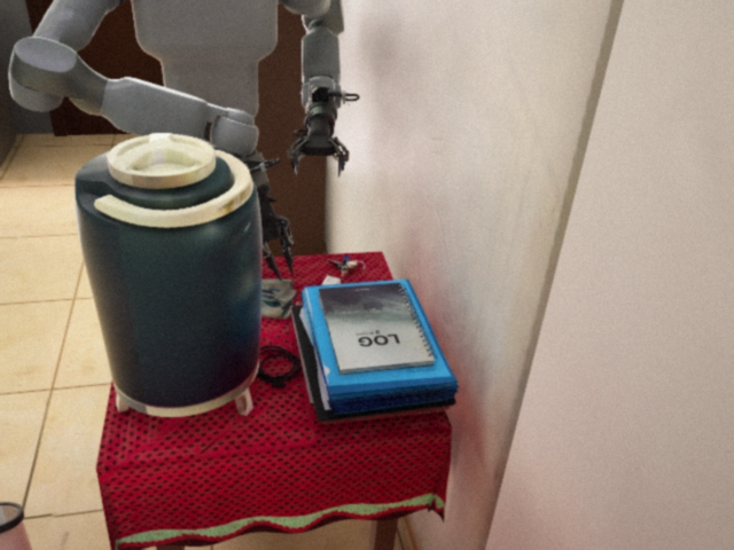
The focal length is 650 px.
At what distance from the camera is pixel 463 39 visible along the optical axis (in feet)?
3.612

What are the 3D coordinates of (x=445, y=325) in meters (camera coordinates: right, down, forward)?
(0.160, 0.104, 1.328)

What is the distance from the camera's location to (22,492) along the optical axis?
1819 mm

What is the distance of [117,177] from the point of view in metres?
0.870

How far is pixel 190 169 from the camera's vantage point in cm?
87.7

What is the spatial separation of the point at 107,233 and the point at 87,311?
180.2 cm

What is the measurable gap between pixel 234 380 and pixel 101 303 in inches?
9.39

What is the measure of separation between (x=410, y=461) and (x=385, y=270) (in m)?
0.499

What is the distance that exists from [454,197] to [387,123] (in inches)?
20.39

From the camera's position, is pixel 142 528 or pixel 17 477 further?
pixel 17 477

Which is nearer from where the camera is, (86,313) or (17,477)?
(17,477)

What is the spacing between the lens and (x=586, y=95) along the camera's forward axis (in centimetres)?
74.9

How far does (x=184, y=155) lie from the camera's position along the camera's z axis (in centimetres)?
89.2

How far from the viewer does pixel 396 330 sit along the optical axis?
119.0cm

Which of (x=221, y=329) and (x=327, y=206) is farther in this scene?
(x=327, y=206)

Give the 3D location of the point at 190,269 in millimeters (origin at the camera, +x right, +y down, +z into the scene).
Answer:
(-237, -7, 877)

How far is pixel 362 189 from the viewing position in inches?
79.24
